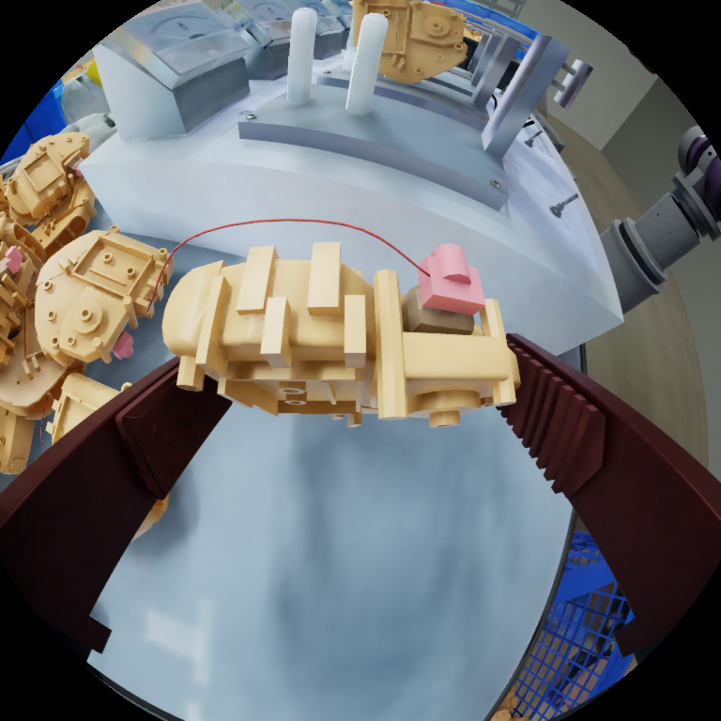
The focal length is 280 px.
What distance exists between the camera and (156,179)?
0.10 m

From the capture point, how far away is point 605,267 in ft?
0.36

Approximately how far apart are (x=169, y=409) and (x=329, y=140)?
0.365ft

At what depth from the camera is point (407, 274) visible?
0.427 feet

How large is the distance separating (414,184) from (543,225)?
6.8 centimetres

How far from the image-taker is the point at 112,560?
27 mm

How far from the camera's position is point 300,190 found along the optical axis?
0.315 feet

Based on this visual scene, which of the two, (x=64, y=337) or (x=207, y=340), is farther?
(x=64, y=337)

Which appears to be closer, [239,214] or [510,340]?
[510,340]

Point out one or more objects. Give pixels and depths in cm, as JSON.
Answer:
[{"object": "tan subassembly", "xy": [302, 328], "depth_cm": 4.5}, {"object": "gearbox", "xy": [118, 282], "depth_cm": 10.2}]

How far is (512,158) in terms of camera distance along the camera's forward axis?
130 mm

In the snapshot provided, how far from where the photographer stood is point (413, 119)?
104 millimetres

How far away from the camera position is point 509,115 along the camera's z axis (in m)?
0.08

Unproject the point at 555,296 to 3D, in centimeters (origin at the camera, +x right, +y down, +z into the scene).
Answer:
(9.0, -3.0, 10.7)

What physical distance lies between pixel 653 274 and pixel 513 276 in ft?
1.55

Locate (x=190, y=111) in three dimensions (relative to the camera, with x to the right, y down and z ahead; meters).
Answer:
(-0.084, -0.122, 0.082)

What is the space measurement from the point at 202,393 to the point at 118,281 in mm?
101

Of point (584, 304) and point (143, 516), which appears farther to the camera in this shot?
point (584, 304)
